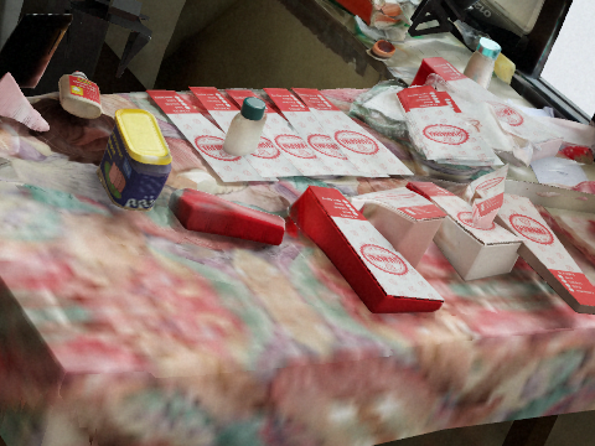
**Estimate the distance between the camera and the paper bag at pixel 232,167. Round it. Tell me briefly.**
2.8 m or so.

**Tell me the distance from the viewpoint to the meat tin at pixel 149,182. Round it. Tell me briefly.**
2.6 m, roughly.

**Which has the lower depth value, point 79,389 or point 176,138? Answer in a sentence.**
Point 79,389 is closer to the camera.

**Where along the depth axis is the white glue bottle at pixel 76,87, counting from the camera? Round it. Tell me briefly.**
Around 2.8 m.

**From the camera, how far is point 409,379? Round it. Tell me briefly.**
Estimated at 2.6 m.

